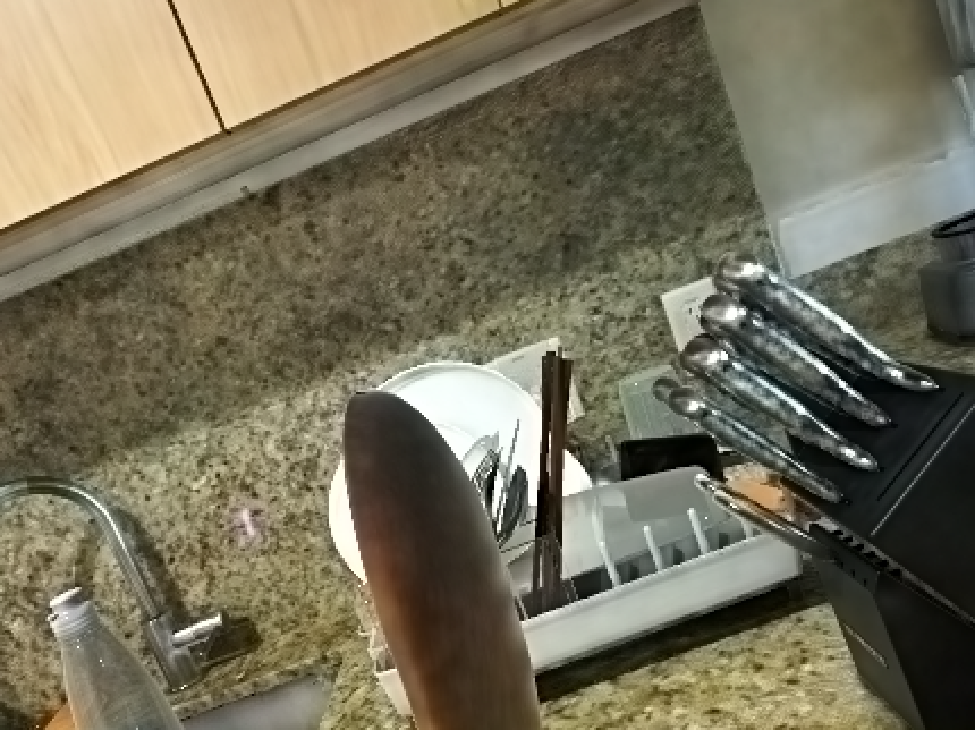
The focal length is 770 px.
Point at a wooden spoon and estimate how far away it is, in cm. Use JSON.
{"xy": [420, 613], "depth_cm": 11.3}
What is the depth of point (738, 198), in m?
0.981
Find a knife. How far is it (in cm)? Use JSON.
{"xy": [842, 393], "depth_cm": 46.8}
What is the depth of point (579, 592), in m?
0.681
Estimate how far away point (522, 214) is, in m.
0.997
